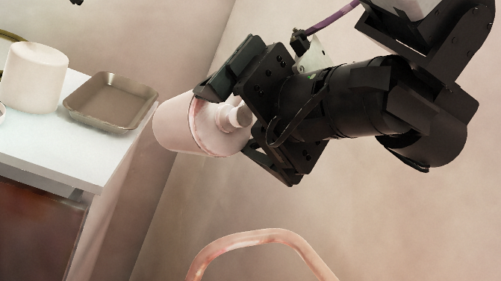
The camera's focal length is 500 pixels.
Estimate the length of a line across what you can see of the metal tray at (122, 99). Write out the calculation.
True size ~ 11.8 cm
Edges: (76, 89), (145, 115)
Size in the image = sqrt((145 - 76)**2 + (115 - 89)**2) = 74 px
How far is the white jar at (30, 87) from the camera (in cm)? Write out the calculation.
True size ~ 11.1 cm
Edges: (24, 112), (42, 44)
Size in the image = sqrt((42 - 24)**2 + (112 - 44)**2) = 70 px
Depth = focal length * true size / size in the image = 500 * 11.1 / 70 = 79.3 cm
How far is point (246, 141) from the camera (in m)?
0.515
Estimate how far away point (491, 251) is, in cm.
53.0
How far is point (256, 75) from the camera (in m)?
0.404
